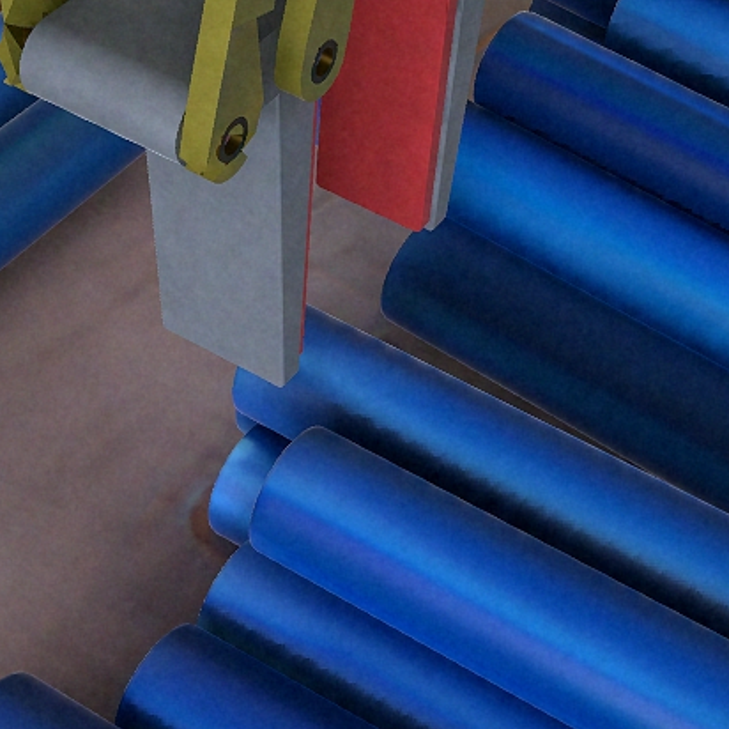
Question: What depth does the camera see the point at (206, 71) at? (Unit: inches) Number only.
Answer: 7.8

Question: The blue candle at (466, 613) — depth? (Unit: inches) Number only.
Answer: 10.4

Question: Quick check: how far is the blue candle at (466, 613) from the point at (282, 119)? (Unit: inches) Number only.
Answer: 3.3

